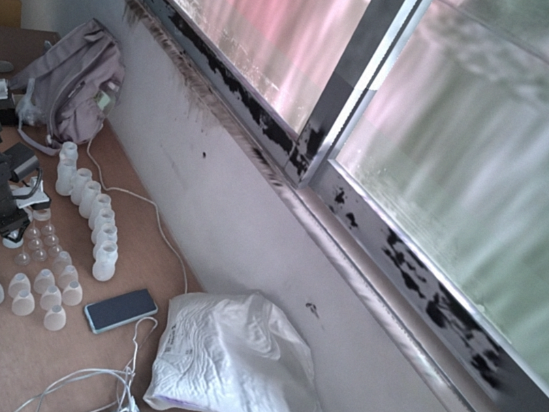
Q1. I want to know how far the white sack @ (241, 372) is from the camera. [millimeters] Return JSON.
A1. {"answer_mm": 872}

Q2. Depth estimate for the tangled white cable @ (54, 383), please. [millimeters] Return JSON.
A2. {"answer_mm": 782}

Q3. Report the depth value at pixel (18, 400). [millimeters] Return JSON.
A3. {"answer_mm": 793}

